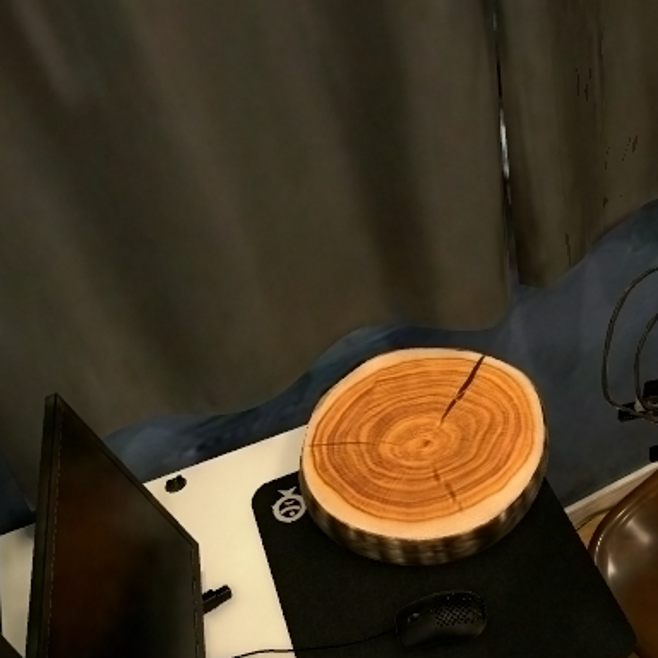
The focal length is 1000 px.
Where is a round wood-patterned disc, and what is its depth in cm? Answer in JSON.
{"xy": [424, 458], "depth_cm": 138.7}
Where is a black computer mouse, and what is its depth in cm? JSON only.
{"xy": [461, 610], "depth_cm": 126.6}
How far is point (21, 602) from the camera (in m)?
1.415
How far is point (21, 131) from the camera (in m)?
1.094
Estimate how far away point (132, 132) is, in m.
1.076
